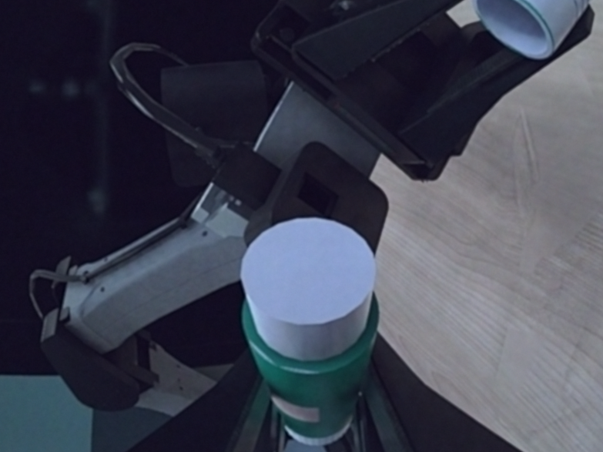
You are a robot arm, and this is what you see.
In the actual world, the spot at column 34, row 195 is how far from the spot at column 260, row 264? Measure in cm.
approximately 158.8 centimeters
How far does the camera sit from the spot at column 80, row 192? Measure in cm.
approximately 127.5 centimeters
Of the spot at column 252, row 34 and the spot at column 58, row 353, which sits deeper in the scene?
the spot at column 252, row 34
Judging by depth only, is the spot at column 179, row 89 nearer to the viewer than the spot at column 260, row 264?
nope
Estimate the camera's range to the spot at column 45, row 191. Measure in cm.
approximately 120.6 centimeters
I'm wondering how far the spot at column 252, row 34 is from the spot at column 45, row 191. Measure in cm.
approximately 102.0 centimeters
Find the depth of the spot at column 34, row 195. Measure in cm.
approximately 120.4 centimeters
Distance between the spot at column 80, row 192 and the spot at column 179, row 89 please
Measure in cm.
approximately 137.2 centimeters
